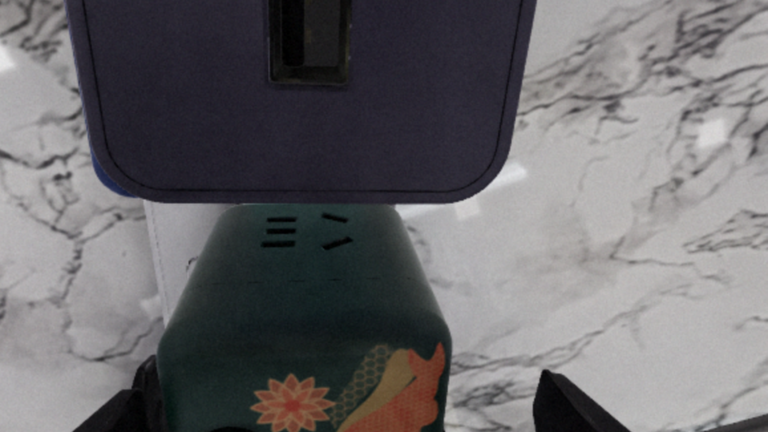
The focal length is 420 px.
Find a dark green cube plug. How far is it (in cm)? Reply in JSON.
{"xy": [298, 334], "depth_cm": 7.6}
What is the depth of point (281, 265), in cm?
9.4
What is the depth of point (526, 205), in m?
0.169
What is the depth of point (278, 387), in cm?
7.8
